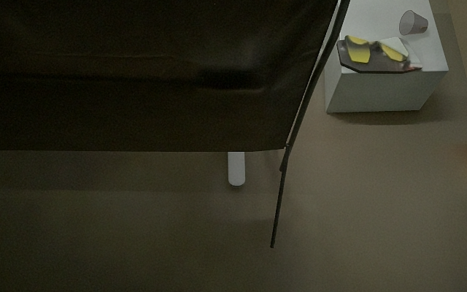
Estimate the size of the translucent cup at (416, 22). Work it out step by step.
Actual size ≈ 11.4 cm
Edge pixels: (399, 22), (428, 22)
Size in pixels = 428 − 399 = 29 px
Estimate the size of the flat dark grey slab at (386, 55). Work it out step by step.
Actual size ≈ 32.4 cm
Edge pixels: (337, 53), (417, 57)
Size in pixels = √((417 − 337)² + (57 − 53)²) = 80 px
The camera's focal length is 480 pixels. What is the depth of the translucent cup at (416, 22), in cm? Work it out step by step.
Distance = focal length × actual size ÷ size in pixels = 480 × 11.4 ÷ 29 = 188.7 cm
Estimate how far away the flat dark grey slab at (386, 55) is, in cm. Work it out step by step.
Distance = focal length × actual size ÷ size in pixels = 480 × 32.4 ÷ 80 = 194.4 cm
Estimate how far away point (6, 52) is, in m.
1.15
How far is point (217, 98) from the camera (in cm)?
132.4
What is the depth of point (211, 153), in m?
2.09
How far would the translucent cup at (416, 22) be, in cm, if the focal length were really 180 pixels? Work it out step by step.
Distance = focal length × actual size ÷ size in pixels = 180 × 11.4 ÷ 29 = 70.8 cm
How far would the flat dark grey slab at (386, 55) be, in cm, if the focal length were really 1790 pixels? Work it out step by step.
Distance = focal length × actual size ÷ size in pixels = 1790 × 32.4 ÷ 80 = 725.0 cm
